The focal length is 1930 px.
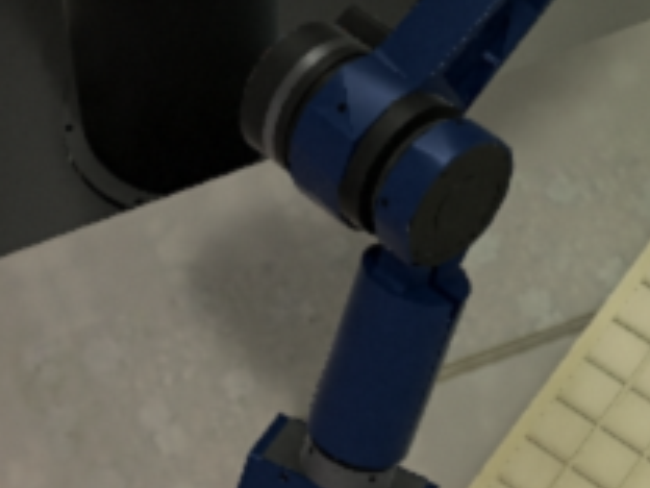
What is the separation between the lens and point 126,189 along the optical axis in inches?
60.42

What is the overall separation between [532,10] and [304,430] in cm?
21.4

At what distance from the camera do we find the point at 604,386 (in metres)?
1.079

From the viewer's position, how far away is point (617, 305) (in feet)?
3.605

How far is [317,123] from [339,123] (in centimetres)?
1.0

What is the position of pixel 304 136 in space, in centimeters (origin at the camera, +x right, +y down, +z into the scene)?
(-0.8, -4.4, 79.4)

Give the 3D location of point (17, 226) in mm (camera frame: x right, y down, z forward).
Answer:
(-245, -14, 1530)

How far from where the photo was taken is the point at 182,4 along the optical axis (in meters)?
1.300

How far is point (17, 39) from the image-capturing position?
161.0 cm

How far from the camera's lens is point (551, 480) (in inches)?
41.44

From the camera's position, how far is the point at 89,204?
154.1cm

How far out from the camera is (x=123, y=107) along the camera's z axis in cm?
142.9

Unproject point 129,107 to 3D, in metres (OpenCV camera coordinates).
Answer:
(-0.144, -0.100, 1.425)

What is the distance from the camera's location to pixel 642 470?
1057 millimetres
